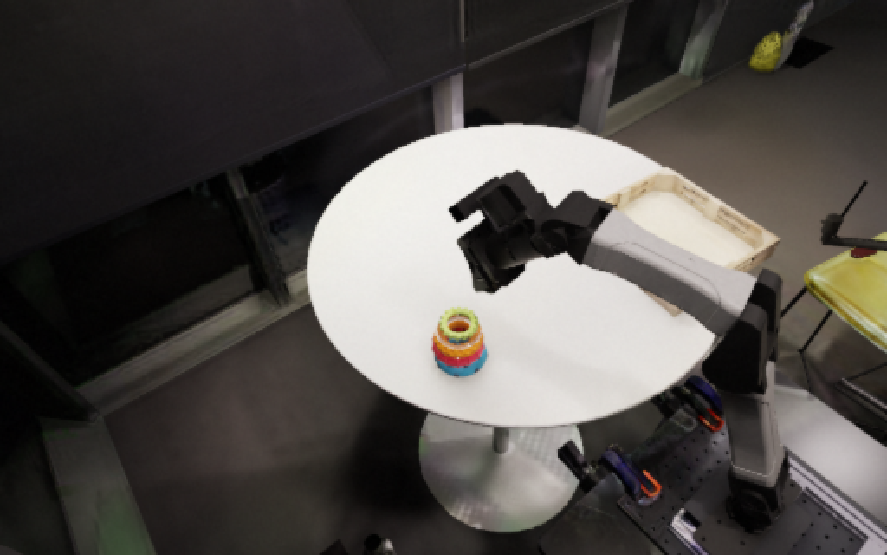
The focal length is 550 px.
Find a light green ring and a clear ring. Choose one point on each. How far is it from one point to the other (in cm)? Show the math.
Light green ring: pixel (468, 332), depth ≈ 91.4 cm
Clear ring: pixel (453, 346), depth ≈ 91.9 cm
Difference in the image plane ≈ 3.5 cm
Depth difference = 91.9 − 91.4 = 0.5 cm
Total distance = √(difference in the image plane² + depth difference²) = √(3.5² + 0.5²) = 3.5 cm
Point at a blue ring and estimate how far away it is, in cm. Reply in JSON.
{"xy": [470, 372], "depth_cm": 96.8}
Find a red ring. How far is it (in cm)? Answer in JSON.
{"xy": [446, 359], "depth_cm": 95.2}
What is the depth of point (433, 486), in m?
1.907
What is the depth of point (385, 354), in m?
1.028
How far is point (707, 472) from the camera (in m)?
0.942
